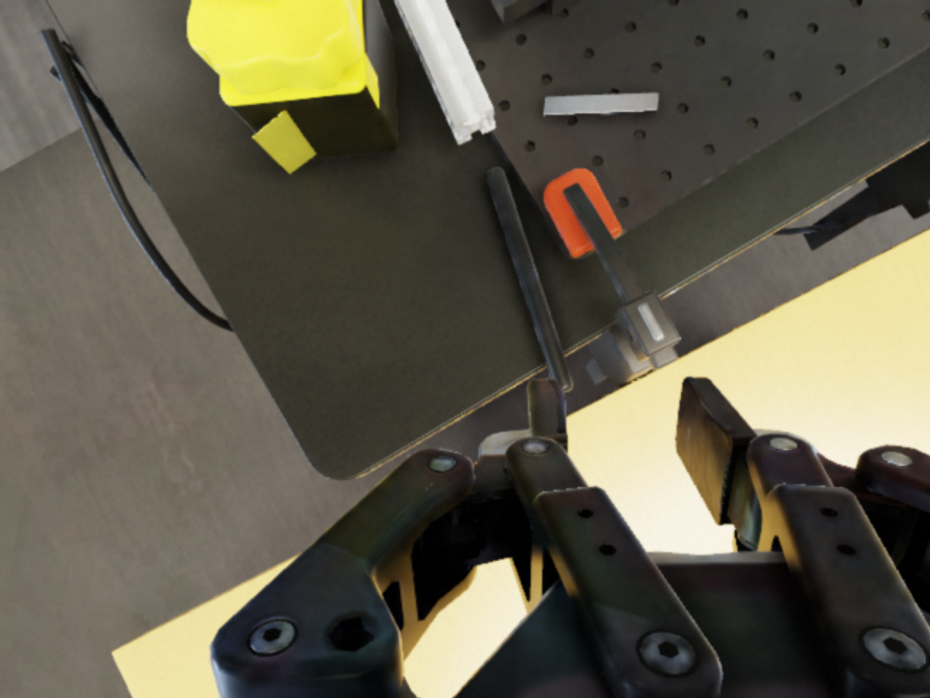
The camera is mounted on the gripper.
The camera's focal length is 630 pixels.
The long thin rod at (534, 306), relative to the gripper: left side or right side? left
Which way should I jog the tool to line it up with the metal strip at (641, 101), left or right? right
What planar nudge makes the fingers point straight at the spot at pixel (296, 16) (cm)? left: 11.4, up: 10.8
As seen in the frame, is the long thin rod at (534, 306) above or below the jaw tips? above
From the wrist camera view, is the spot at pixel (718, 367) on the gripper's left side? no
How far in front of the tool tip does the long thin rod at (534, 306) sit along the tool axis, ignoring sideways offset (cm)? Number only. 16.4
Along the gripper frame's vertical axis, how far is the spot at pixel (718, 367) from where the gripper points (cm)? down: 6.0
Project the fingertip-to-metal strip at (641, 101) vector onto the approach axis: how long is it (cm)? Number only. 20.5
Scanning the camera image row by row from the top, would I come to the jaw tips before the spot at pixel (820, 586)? yes
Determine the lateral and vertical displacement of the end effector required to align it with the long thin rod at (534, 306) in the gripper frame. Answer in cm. left: 1.3, down: 1.8
